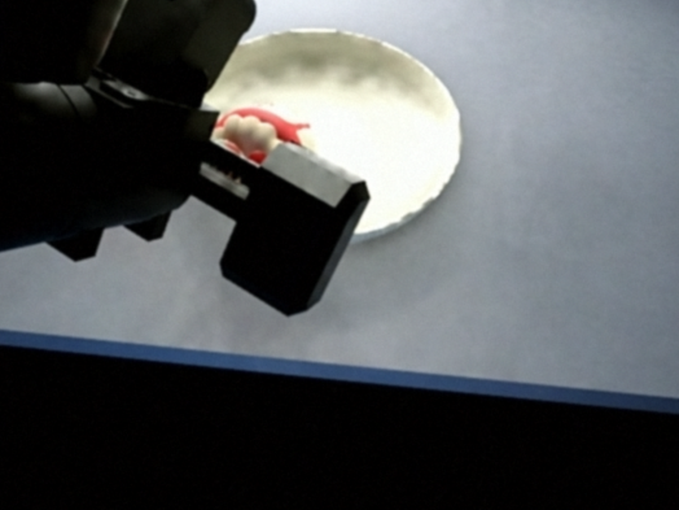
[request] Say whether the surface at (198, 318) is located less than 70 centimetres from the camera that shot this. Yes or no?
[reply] Yes
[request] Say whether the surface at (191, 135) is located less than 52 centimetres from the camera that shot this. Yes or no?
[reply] Yes
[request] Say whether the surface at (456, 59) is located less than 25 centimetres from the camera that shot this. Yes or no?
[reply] No
